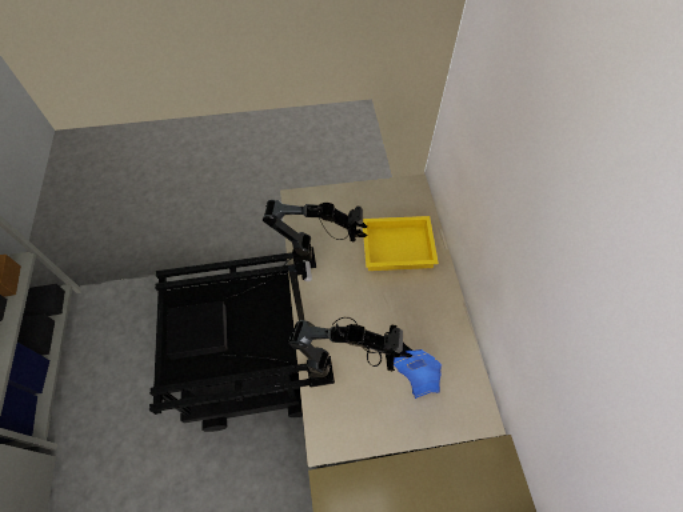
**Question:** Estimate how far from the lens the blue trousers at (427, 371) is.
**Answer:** It's 1.80 metres away.

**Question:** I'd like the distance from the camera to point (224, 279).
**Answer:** About 2.30 metres from the camera.

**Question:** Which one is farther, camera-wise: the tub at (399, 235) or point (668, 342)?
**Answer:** The tub at (399, 235) is the more distant one.

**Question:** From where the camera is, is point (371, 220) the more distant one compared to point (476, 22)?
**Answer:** yes

